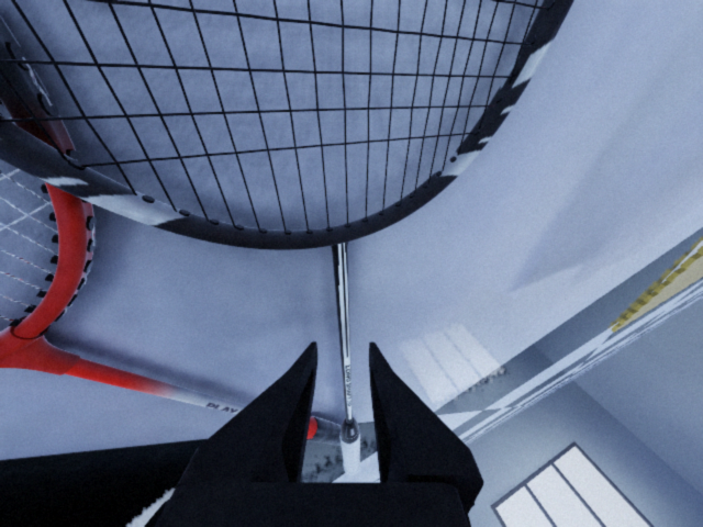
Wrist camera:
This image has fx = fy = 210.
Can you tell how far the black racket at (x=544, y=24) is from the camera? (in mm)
79 millimetres, roughly.

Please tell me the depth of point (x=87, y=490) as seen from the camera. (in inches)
I'd say 7.0 inches.

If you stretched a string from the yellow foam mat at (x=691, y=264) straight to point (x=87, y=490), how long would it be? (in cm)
~129.4 centimetres

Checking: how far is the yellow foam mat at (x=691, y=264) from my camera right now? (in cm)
About 61.9 centimetres.

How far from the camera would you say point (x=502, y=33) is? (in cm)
8.8 centimetres.

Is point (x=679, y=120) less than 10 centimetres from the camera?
no

